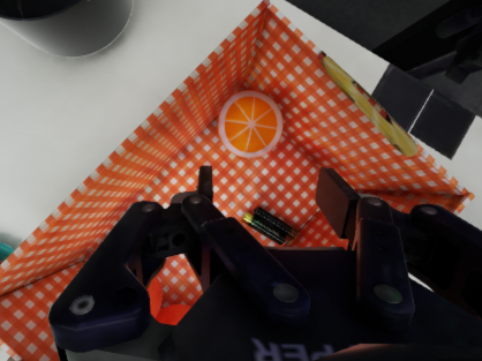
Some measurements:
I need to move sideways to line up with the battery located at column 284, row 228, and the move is 3.7 cm right.
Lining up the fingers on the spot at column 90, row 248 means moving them 13.8 cm left and 10.2 cm down.
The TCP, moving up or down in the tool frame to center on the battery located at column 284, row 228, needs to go 8.5 cm down.
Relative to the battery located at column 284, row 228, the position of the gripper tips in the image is higher.
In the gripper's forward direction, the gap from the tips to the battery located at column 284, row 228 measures 7.2 cm.
